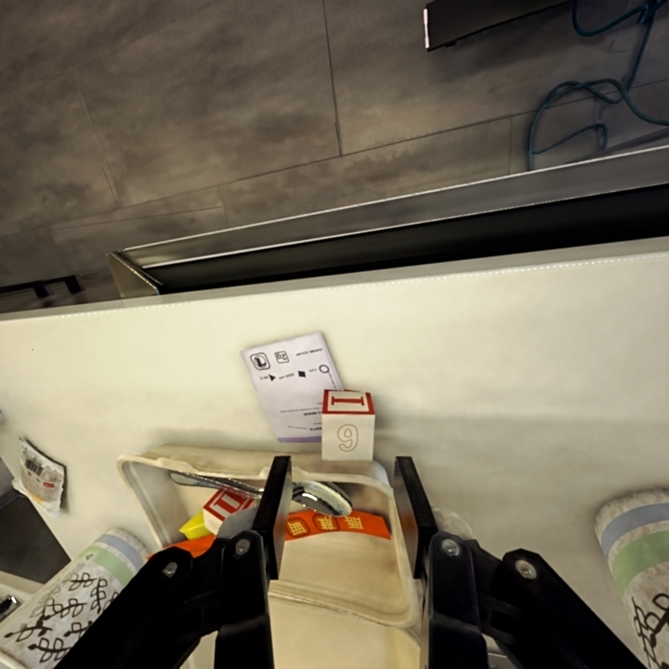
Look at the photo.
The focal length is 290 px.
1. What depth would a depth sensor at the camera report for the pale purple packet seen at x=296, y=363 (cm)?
18.3
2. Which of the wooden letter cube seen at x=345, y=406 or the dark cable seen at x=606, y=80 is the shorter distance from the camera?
wooden letter cube
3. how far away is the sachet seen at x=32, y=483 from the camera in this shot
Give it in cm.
33.1
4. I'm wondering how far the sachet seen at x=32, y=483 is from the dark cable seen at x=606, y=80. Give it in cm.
123.2
